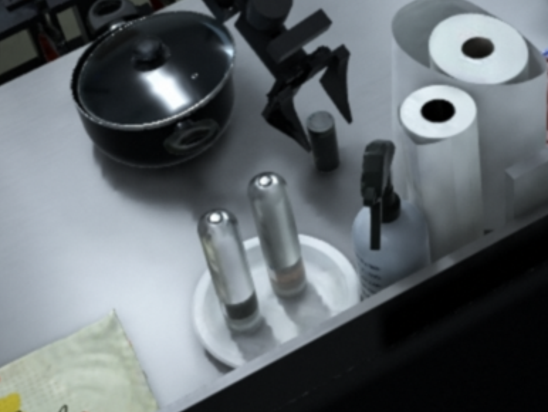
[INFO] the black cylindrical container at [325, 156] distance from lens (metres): 1.8
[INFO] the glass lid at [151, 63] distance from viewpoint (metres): 1.9
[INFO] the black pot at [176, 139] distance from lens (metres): 1.8
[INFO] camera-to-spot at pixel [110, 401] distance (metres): 1.7
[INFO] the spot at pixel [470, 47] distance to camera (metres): 1.6
